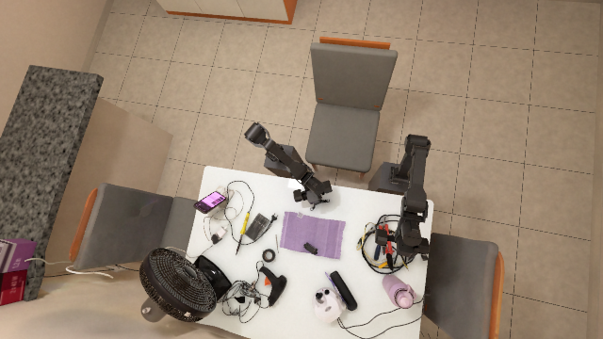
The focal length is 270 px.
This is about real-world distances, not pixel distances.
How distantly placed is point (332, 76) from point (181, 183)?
5.328ft

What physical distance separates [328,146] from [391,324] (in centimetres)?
102.8

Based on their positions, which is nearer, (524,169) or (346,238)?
(346,238)

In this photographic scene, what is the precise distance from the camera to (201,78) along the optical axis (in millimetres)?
2540

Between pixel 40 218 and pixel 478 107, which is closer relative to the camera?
pixel 40 218

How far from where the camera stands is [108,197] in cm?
141.0

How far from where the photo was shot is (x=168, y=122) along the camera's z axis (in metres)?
2.503

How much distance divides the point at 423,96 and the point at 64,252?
275.4cm

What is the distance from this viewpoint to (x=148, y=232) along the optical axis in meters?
1.673

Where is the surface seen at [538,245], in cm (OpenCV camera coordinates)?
(165.3, 52.9, 188.4)

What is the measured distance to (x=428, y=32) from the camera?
2.295m

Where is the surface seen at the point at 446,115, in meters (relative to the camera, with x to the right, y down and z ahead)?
(1.148, -0.430, 2.144)

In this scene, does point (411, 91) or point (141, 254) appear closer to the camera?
point (141, 254)

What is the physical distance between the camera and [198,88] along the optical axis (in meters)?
2.525

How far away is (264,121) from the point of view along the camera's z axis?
2.365 meters

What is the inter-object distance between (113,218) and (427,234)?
161.9 centimetres

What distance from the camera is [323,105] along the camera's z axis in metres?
1.804
